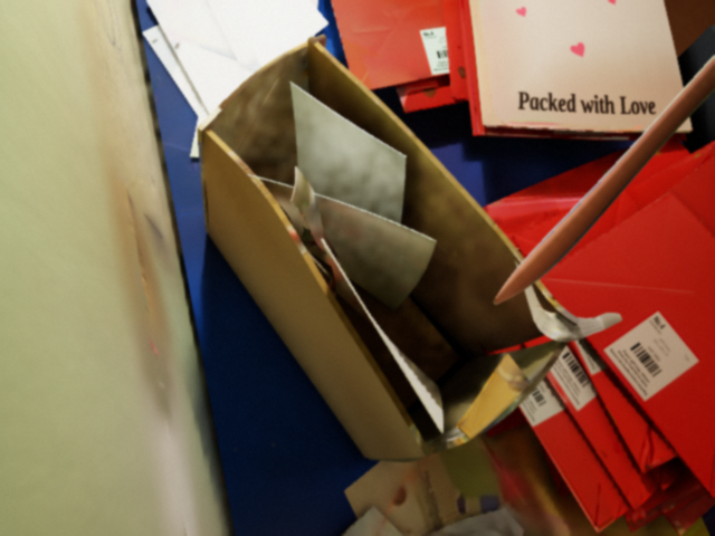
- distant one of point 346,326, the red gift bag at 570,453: red gift bag at 570,453
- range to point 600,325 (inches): 12.6
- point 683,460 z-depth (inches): 15.9
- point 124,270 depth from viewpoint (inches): 11.6
